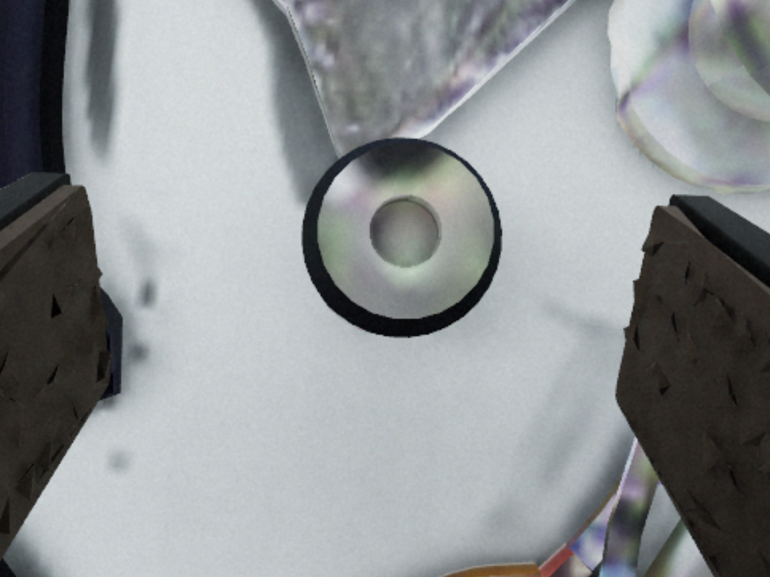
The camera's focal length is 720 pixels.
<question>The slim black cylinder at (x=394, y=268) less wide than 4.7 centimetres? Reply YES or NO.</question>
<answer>YES.</answer>
